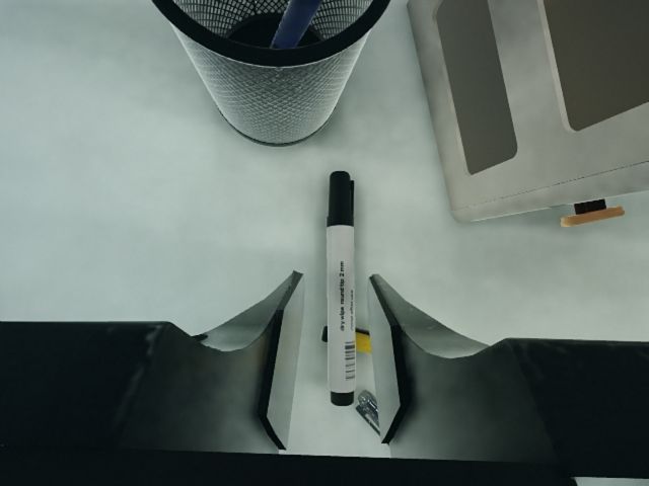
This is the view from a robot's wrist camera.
Next: the white marker @ column 339, row 277 or point column 544, row 14, which is closer to the camera?
=> Out of the white marker @ column 339, row 277 and point column 544, row 14, closest to the camera is point column 544, row 14.
Of point column 288, row 351 and point column 78, row 407, which is a longer way from the camera?
=> Out of point column 288, row 351 and point column 78, row 407, the one further from the camera is point column 288, row 351.
Find the depth of point column 389, row 333.
=> The photo places point column 389, row 333 at a depth of 0.089 metres.
Estimate the distance between the camera and point column 268, row 393.
=> Looking through the camera, point column 268, row 393 is about 0.081 metres away.
